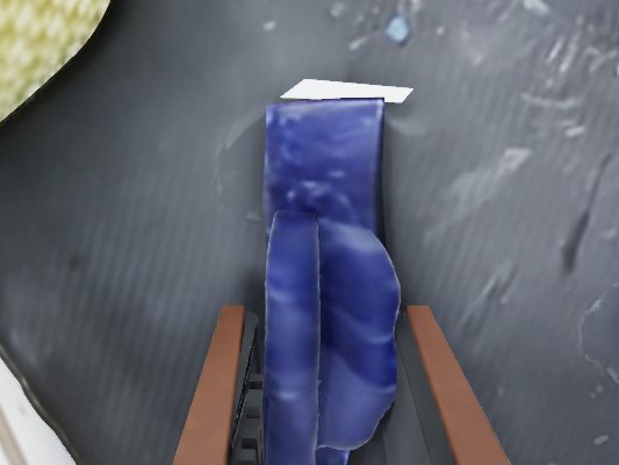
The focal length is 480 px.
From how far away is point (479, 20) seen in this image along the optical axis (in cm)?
10.0

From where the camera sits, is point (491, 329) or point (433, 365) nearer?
point (433, 365)

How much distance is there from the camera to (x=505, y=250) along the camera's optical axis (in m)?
0.108

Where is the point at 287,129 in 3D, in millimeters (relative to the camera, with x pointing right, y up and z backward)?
(-4, 20, -95)

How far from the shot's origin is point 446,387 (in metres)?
0.073

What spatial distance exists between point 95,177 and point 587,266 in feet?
0.357

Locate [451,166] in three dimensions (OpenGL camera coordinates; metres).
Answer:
(0.030, 0.014, -0.104)

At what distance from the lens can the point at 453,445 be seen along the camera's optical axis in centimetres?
6.4

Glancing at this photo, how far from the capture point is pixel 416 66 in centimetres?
10.1

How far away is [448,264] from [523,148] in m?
0.029

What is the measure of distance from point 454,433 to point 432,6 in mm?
80

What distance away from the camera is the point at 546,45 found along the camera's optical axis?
0.101 m

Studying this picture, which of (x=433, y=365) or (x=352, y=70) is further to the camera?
(x=352, y=70)

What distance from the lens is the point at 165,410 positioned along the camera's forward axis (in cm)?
11.1

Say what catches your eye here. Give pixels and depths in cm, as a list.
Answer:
- blue articulating paper strip (307, 328): 8.0 cm

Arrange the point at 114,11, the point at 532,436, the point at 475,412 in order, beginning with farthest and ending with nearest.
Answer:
1. the point at 532,436
2. the point at 114,11
3. the point at 475,412

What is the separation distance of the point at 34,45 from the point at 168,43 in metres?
0.029

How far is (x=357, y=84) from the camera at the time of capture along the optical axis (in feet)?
0.318
